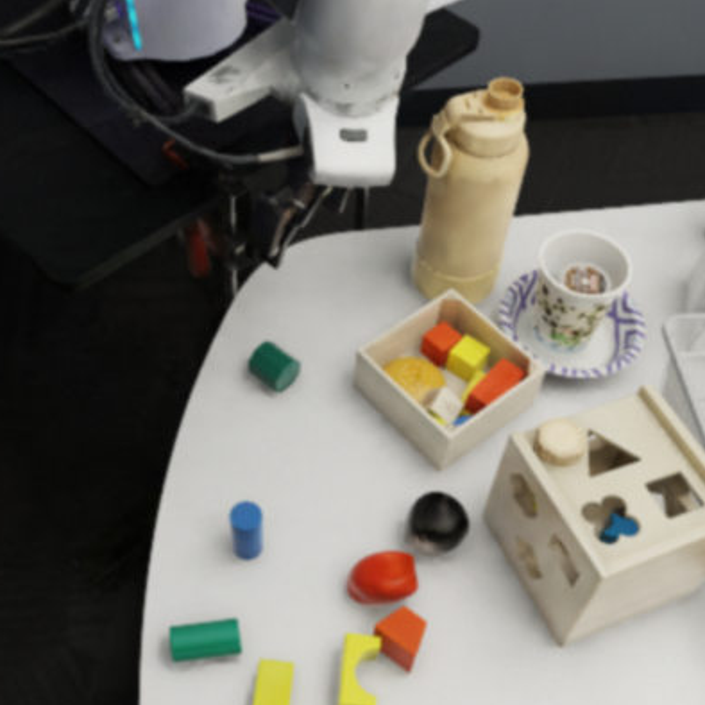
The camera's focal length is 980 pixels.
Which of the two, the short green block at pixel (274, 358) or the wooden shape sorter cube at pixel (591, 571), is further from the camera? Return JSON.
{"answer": "short green block"}
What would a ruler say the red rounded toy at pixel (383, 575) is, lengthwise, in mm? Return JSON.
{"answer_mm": 65}
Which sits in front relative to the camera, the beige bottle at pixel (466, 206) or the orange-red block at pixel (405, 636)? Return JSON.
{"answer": "orange-red block"}
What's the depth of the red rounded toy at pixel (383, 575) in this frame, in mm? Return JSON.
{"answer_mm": 847}
